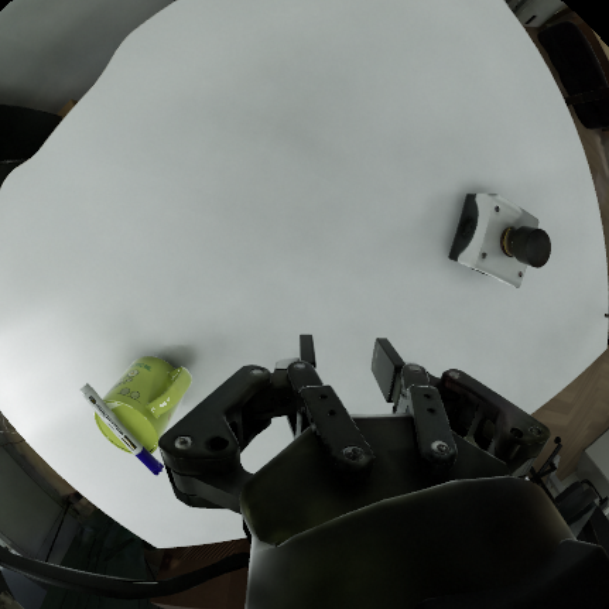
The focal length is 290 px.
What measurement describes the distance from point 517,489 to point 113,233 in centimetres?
37.4

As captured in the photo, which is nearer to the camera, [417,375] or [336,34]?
[417,375]

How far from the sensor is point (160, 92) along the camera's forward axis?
0.233 metres

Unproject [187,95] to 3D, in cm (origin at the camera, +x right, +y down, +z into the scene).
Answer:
(-11.8, -22.4, 23.7)

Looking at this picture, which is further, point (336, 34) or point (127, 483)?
point (127, 483)

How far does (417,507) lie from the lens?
34 millimetres

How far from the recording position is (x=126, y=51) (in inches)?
8.14

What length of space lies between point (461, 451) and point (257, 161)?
286 mm

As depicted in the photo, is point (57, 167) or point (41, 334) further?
point (41, 334)

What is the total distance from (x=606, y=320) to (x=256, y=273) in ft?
2.054

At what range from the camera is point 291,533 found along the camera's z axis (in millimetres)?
49

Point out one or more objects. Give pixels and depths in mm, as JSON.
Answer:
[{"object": "yellow green cup", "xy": [147, 377], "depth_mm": 293}, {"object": "emergency stop button box", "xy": [495, 243], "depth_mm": 243}, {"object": "white marker", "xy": [93, 397], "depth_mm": 230}]

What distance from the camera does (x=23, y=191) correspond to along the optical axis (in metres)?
0.248

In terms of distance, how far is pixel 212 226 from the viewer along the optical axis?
0.287m

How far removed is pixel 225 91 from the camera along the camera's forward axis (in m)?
0.239

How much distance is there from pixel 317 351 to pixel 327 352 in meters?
0.012

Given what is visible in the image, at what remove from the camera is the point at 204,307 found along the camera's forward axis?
1.035 ft

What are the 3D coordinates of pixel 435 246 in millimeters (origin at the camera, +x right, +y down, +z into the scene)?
(146, -66, 301)
